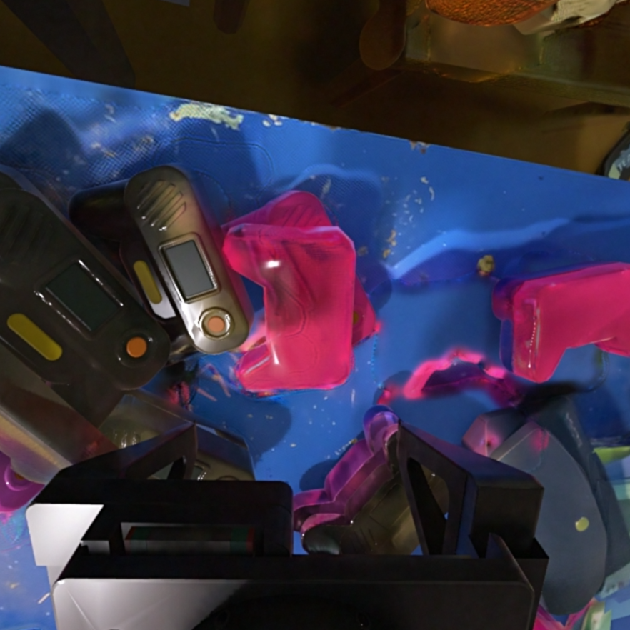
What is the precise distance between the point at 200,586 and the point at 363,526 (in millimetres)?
268

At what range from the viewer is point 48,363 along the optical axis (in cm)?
16.9

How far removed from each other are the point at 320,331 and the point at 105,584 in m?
0.17

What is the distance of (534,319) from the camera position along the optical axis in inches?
11.38

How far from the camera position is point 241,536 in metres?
0.09

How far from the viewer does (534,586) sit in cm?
11.3

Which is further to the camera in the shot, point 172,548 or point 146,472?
point 146,472

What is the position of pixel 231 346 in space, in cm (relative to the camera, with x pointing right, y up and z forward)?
(-5.0, -1.8, 23.0)

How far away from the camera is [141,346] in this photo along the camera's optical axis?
7.74 inches

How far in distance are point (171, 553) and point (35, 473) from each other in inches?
6.50

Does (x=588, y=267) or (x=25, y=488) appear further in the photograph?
(x=588, y=267)

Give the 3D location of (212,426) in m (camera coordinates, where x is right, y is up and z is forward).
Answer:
(-0.072, -0.077, 0.274)

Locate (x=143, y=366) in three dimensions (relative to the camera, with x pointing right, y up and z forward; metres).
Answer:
(-0.089, -0.026, 0.199)

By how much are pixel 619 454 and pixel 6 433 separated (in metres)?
0.49

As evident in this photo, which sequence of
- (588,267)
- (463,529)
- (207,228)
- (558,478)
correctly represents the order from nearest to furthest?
(463,529)
(207,228)
(588,267)
(558,478)

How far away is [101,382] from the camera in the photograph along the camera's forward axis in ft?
0.61

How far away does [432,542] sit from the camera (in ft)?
0.49

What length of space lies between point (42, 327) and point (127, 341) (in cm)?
3.7

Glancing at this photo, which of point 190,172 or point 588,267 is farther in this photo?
point 588,267

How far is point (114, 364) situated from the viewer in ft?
0.62

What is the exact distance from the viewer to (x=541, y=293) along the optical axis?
0.28 metres

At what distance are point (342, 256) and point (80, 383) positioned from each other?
0.15m

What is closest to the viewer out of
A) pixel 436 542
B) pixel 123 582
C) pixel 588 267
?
pixel 123 582
